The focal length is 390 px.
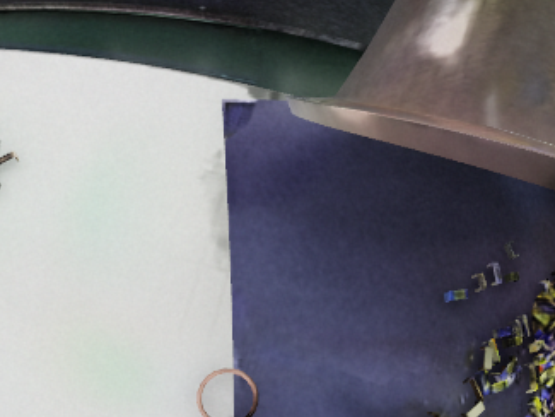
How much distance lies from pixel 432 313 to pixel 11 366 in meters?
0.188

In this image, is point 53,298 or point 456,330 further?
point 456,330

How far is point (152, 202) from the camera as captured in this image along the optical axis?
0.551 ft

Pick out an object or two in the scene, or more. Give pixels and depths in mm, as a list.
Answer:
- fume hood funnel (540, 14): 66 mm
- white paper sheet (111, 265): 151 mm

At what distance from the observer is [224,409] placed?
0.446ft

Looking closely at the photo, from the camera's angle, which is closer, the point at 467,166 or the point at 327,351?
the point at 327,351

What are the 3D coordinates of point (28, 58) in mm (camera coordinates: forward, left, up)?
(194, 150, 97)

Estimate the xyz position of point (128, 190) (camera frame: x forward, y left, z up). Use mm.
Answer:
(168, 67, 9)

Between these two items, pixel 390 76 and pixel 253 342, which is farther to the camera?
pixel 253 342

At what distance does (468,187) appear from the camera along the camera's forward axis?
0.687ft

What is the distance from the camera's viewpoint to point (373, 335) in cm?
16.0

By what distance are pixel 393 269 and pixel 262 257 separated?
0.063 m

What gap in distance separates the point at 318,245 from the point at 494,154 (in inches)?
4.82

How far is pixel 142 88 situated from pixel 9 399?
16.9 centimetres

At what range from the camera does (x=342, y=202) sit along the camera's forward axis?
18.6 cm

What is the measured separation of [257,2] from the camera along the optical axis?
0.784 feet

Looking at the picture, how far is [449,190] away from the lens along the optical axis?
8.06 inches

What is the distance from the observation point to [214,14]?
0.226m
